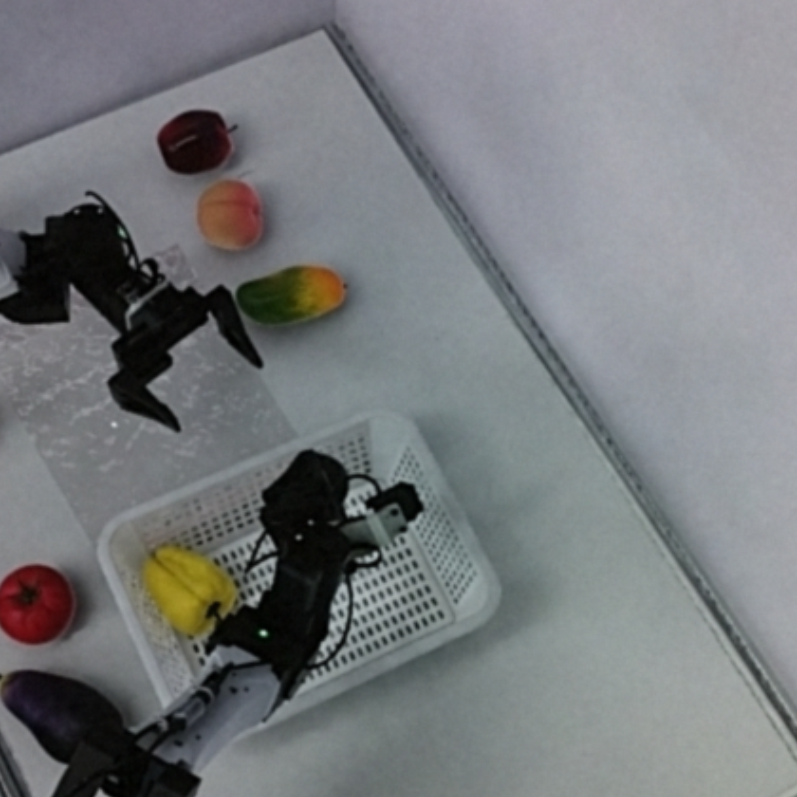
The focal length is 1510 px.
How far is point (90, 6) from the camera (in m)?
1.696
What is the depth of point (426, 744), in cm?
157.4
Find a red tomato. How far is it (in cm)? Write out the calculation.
Pixel: (29, 608)
Opposite edges: (35, 563), (35, 645)
Apparent span = 645 - 563 = 82 px
True span ~ 8.3 cm
Depth = focal length * true span / apparent span = 1510 * 8.3 / 82 = 152.8 cm
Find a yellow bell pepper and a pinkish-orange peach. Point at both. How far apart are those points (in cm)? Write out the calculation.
Yellow bell pepper: pixel (186, 587), depth ~ 153.7 cm
Pinkish-orange peach: pixel (217, 209), depth ~ 171.9 cm
Difference across the image ~ 41.4 cm
Depth difference = 171.9 - 153.7 = 18.2 cm
Distance = sqrt(difference across the image**2 + depth difference**2) = sqrt(41.4**2 + 18.2**2) = 45.2 cm
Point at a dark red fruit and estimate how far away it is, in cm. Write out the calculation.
Pixel: (186, 147)
Opposite edges: (157, 143), (231, 143)
Apparent span = 231 - 157 = 74 px
True span ~ 8.4 cm
Depth = focal length * true span / apparent span = 1510 * 8.4 / 74 = 171.4 cm
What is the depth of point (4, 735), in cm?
155.5
